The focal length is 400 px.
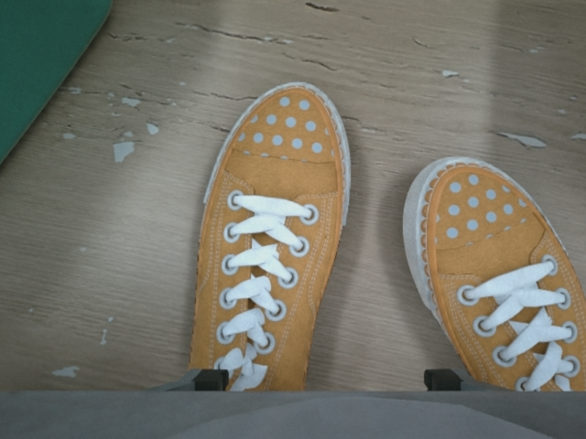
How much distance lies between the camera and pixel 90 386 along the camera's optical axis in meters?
0.266

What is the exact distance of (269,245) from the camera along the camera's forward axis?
0.213m

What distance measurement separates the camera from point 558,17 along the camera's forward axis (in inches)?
10.25

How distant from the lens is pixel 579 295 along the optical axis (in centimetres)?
21.0

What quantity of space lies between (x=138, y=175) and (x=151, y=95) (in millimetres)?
55

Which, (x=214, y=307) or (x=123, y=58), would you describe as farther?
(x=123, y=58)

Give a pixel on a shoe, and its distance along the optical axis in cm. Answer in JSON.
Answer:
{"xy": [494, 268], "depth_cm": 20.5}

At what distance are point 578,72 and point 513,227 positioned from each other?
136 millimetres

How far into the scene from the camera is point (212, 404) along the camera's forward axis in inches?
3.87

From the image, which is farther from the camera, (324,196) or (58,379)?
(58,379)

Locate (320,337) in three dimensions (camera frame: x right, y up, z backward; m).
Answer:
(0.018, -0.076, -0.257)

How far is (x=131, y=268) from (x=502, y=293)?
22.6 cm

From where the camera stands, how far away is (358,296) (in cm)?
25.7

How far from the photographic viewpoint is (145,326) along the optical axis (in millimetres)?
266

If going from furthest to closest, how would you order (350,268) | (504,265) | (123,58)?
(123,58) → (350,268) → (504,265)

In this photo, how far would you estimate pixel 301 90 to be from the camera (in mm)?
221

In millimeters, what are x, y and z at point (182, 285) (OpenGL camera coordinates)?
(-72, -44, -266)

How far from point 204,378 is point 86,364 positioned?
0.538 feet
